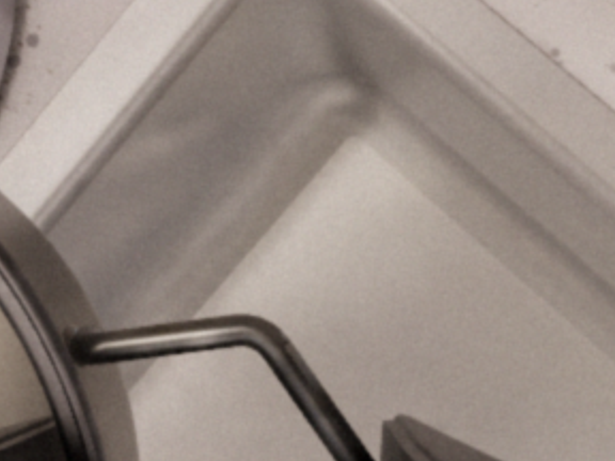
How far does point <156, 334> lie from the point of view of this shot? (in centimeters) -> Estimated at 8.3 centimetres.
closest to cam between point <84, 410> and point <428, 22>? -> That would be point <84, 410>.
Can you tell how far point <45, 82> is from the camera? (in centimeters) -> Around 17.9 centimetres.
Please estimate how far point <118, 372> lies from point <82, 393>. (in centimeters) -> Estimated: 2.3 centimetres.
